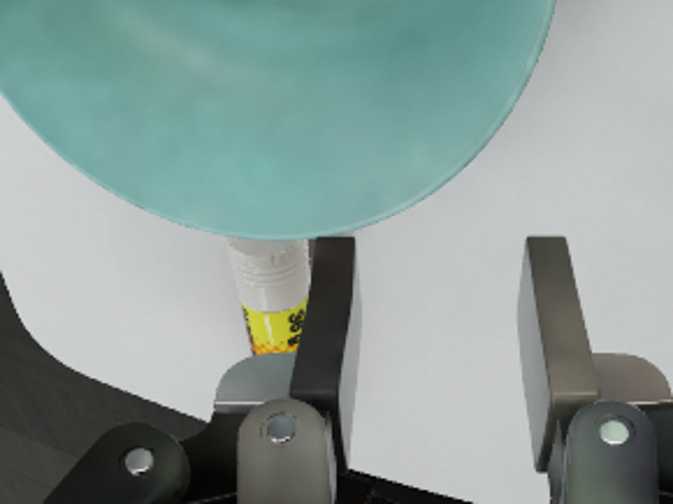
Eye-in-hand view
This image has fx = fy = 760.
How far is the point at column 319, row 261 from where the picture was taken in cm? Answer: 12.7
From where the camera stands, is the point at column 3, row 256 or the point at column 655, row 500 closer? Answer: point at column 655, row 500
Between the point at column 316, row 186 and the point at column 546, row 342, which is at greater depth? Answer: point at column 316, row 186
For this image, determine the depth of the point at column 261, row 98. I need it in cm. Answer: 23.5
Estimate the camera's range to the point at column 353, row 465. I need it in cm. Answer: 39.7
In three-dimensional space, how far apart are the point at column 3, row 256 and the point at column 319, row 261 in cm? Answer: 31.8
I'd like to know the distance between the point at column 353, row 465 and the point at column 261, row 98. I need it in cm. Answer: 23.2
